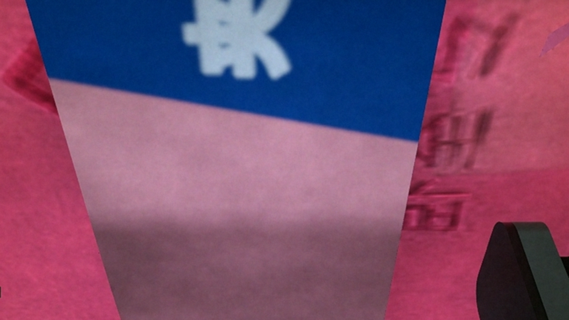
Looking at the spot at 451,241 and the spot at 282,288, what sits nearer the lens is the spot at 282,288.
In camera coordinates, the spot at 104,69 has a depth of 3.5 inches.
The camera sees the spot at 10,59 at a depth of 5.6 inches.
